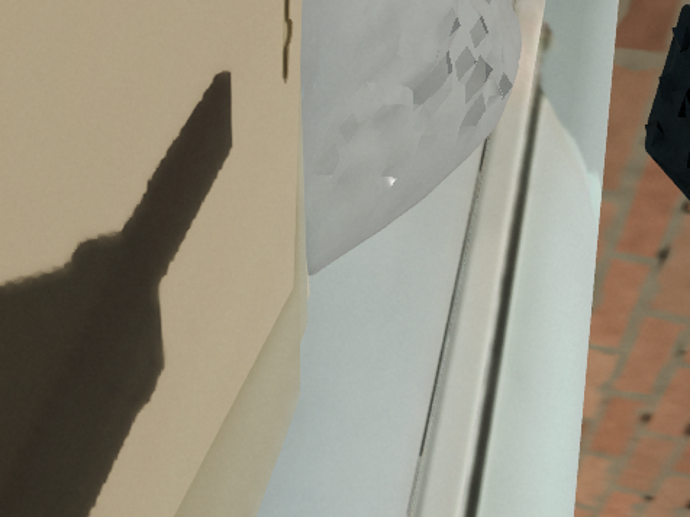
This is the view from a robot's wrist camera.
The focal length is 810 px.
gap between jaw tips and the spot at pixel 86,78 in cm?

I'd put it at 3.9 cm.

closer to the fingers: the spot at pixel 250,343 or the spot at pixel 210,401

That's the spot at pixel 210,401.

